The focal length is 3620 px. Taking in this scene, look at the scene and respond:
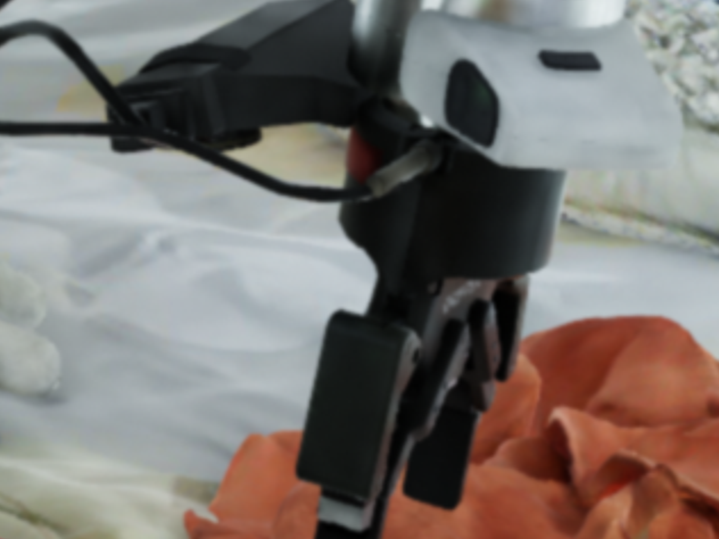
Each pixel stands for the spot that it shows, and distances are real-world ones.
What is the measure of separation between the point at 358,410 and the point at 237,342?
638 millimetres

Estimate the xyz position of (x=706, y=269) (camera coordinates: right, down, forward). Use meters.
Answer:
(0.190, 0.000, 1.996)

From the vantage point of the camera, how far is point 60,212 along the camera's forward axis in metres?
1.908

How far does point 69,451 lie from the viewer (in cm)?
165.1

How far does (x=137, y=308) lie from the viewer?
182.8 cm

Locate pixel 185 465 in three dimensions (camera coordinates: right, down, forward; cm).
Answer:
(-8.0, 9.0, 166.8)

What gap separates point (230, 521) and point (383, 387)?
1.255 ft

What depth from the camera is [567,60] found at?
1165 millimetres

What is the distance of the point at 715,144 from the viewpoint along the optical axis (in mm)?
1998

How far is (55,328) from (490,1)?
0.666 meters

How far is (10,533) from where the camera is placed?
1.489m

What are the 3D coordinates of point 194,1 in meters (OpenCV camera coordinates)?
(-0.107, -0.175, 2.355)

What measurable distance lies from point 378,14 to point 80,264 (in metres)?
0.670

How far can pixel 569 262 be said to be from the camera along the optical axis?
2.001 metres

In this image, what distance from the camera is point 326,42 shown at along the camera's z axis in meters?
1.247

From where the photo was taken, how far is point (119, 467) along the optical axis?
1643 millimetres
